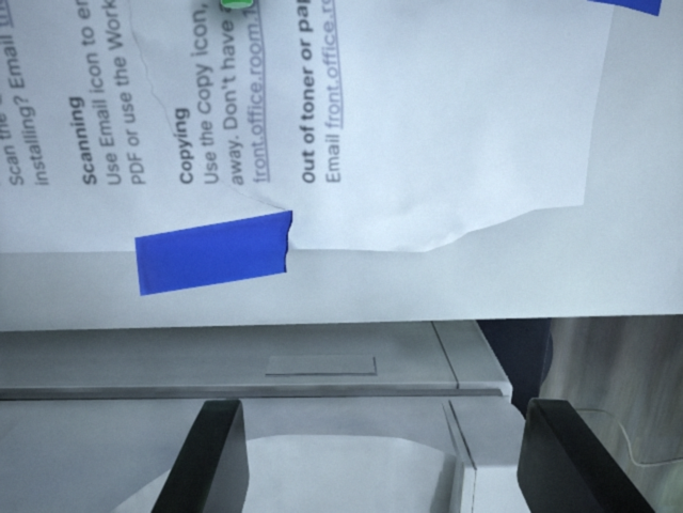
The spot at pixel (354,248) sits 16.0 centimeters from the camera.
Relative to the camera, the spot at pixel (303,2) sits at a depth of 13.4 centimeters.
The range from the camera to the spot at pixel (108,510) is 12.0 centimeters.
